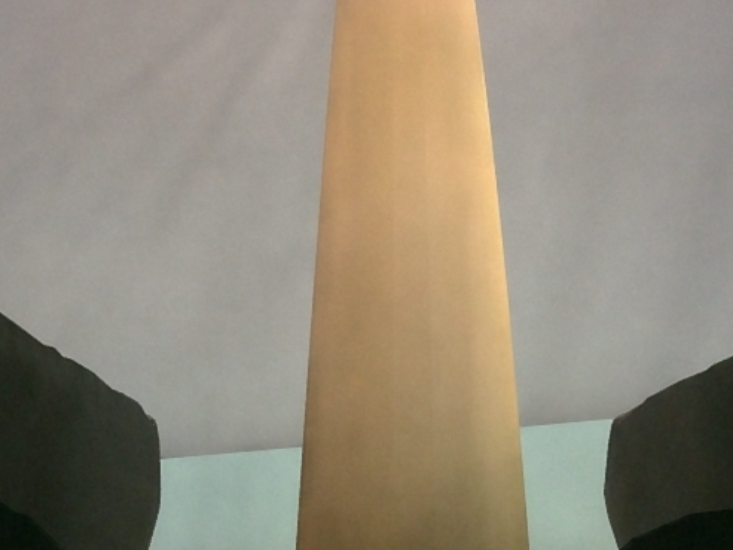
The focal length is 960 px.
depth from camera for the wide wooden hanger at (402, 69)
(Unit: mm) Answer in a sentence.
That's 99 mm.

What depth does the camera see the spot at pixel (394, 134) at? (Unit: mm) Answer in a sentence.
That's 95 mm.

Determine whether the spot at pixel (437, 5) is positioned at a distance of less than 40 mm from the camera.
no

